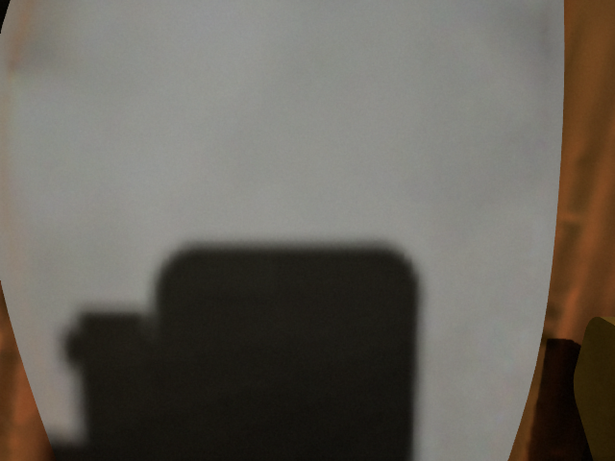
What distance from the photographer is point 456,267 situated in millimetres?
93

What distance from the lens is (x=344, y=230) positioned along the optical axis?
9.2cm

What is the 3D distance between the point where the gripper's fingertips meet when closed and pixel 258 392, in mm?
15

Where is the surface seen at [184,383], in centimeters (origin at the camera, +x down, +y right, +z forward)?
(2.5, -2.0, 9.7)

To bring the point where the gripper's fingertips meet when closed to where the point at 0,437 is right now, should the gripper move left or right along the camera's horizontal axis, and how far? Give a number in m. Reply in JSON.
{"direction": "left", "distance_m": 0.045}

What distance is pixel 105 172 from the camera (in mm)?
91

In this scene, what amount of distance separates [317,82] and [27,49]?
0.143ft

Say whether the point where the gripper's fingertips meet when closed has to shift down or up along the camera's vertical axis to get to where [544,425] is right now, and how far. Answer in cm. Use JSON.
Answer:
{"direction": "down", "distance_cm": 1.7}

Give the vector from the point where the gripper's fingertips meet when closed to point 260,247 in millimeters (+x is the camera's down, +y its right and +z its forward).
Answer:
(-14, 1, 7)

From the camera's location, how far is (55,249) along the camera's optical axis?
3.66 inches

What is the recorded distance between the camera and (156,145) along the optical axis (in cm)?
9.0

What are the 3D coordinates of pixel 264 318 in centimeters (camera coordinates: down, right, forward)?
(1.4, -0.7, 9.5)

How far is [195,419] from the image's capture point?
98 millimetres

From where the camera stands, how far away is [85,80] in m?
0.089

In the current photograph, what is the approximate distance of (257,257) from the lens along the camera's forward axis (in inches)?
3.67

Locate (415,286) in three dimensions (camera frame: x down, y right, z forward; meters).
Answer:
(0.009, 0.017, 0.094)

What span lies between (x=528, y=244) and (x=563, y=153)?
16mm

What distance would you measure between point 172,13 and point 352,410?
0.068 m

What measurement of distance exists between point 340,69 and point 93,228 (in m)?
0.045

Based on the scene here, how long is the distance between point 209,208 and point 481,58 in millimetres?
47

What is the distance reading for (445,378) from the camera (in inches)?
3.79
